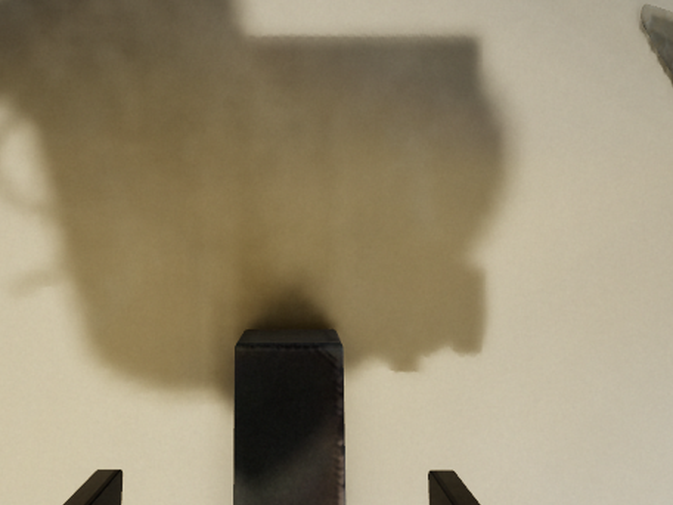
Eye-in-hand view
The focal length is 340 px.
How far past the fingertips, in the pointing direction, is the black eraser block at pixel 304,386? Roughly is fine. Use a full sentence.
Along the gripper's pointing direction, the black eraser block lies ahead of the fingertips by 4 centimeters.
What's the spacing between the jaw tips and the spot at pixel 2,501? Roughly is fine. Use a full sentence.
Measured at the fingertips, my distance to the spot at pixel 2,501 is 17 centimeters.
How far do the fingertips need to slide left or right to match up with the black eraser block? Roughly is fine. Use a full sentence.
Laterally, the black eraser block lies away from the gripper tips by 1 centimeter to the right.
